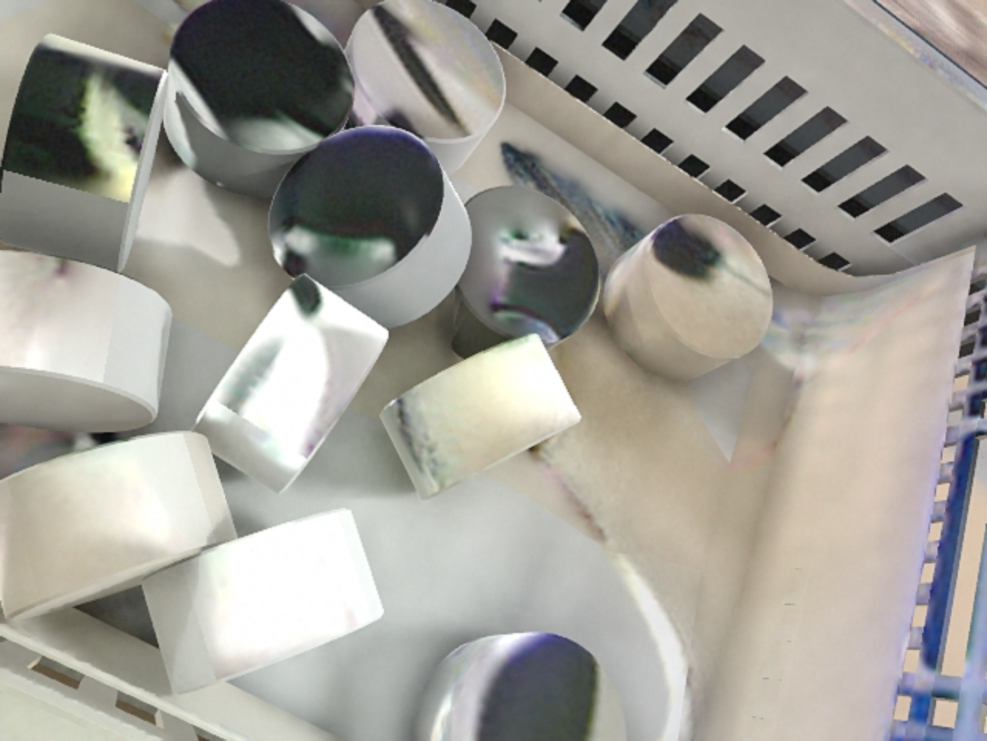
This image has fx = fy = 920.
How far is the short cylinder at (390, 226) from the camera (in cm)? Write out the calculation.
Physical size ≈ 6.0 cm
Edges: (288, 171), (465, 267)
Size in the image = √((465 − 288)² + (267 − 171)²) = 201 px
Depth = focal length × physical size / size in the image = 920 × 6.0 / 201 = 27.5 cm
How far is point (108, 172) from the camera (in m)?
0.225
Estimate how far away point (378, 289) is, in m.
0.256
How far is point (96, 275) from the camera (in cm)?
21.6
